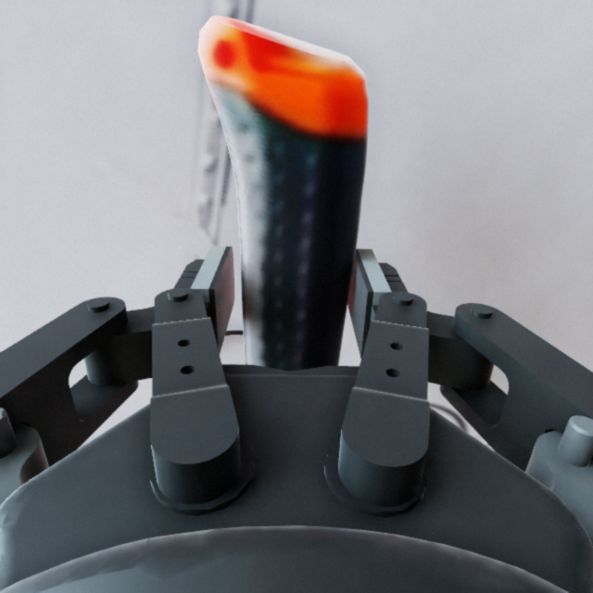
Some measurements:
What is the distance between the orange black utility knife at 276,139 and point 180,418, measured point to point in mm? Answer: Straight line: 85 mm.
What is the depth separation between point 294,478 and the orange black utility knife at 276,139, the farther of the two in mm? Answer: Close to 57 mm.
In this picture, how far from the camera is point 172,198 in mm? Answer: Roughly 194 mm from the viewpoint.
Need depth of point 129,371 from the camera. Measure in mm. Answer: I'd estimate 113 mm.
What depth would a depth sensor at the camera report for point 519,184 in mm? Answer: Looks like 174 mm.
